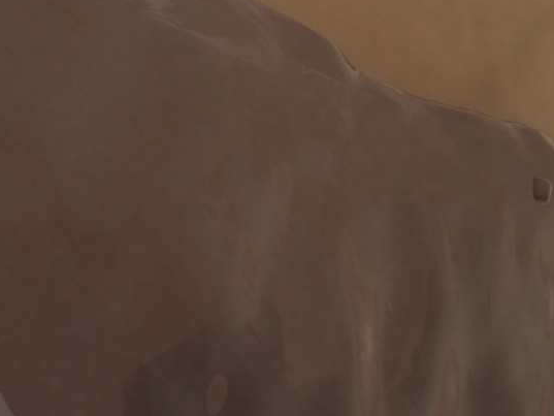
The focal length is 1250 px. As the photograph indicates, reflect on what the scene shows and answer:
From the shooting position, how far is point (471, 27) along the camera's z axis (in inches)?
5.90

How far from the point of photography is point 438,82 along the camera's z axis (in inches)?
5.93

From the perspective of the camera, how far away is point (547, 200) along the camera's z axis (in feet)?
0.463

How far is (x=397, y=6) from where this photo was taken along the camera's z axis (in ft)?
0.483

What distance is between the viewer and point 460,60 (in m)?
0.151

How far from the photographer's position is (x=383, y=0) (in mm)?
146
